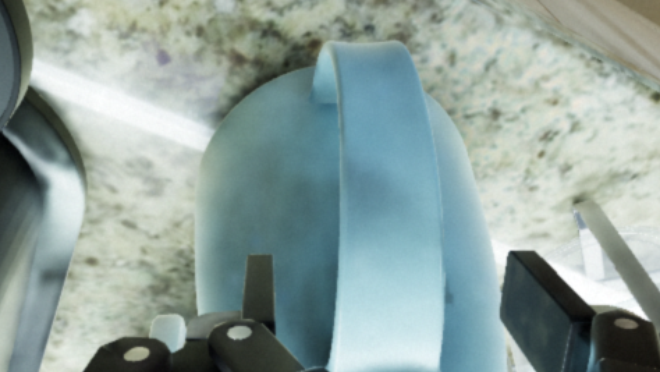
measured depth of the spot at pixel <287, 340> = 6.9 in.
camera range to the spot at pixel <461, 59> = 10.8 in.
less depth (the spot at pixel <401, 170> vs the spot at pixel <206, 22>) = The spot at pixel <401, 170>.
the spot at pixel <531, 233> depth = 13.3 in.
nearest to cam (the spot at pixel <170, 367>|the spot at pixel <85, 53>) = The spot at pixel <170, 367>.
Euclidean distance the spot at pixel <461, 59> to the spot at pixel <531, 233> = 4.6 in.
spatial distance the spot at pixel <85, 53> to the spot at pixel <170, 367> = 7.4 in.
